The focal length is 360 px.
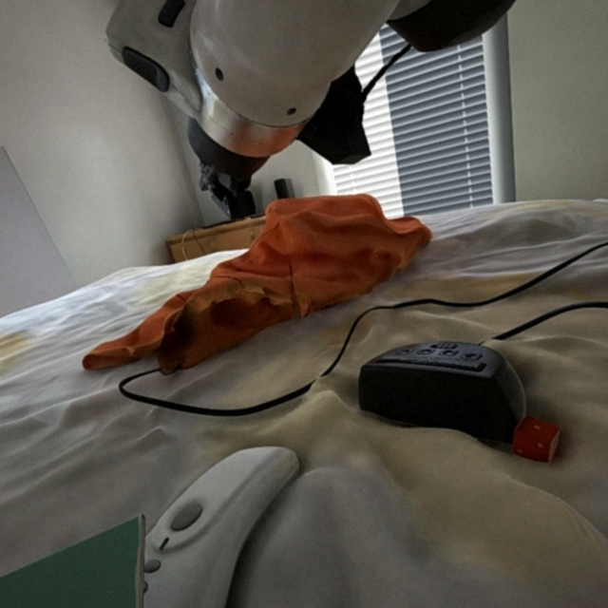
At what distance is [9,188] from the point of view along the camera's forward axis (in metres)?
1.352

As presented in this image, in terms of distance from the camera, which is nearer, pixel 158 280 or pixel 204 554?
pixel 204 554

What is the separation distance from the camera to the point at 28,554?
206mm

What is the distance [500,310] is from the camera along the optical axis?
346mm

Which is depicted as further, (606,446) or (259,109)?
(259,109)

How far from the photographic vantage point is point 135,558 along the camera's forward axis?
0.292 ft

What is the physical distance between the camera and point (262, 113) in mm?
207

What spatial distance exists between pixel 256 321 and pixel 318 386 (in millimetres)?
207

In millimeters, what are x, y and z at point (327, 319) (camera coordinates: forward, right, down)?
(428, 28, 19)

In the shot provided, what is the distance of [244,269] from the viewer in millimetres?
565

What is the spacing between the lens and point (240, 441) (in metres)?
0.254

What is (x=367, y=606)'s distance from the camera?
0.396 feet

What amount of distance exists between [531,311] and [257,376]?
0.260 m

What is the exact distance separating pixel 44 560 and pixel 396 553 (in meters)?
0.116

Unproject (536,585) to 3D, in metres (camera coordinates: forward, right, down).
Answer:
(0.118, 0.077, 0.093)

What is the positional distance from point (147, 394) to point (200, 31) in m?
0.301

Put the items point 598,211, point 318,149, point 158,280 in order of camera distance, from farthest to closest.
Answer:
point 158,280
point 598,211
point 318,149
